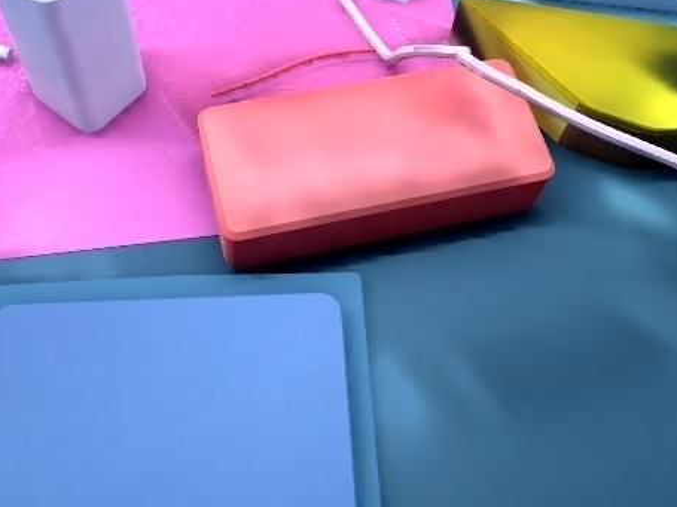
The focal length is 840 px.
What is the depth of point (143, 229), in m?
0.445
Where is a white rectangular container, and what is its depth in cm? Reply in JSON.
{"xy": [84, 64], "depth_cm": 42.2}
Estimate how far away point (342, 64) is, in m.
0.508
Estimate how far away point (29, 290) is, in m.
0.422
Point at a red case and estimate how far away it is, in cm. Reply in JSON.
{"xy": [375, 164], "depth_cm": 43.1}
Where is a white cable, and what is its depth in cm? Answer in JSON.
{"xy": [517, 88], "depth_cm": 41.9}
